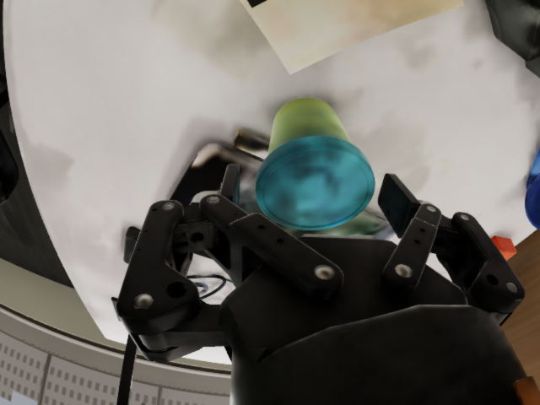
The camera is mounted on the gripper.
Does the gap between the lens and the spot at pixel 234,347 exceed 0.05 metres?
yes
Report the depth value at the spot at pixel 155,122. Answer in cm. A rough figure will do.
approximately 21 centimetres
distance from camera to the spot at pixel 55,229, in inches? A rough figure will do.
approximately 13 inches
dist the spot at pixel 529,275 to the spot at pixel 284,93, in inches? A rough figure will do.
approximately 77 inches
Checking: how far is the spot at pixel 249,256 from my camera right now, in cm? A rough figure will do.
approximately 10 centimetres
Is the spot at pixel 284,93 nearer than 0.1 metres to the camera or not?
no
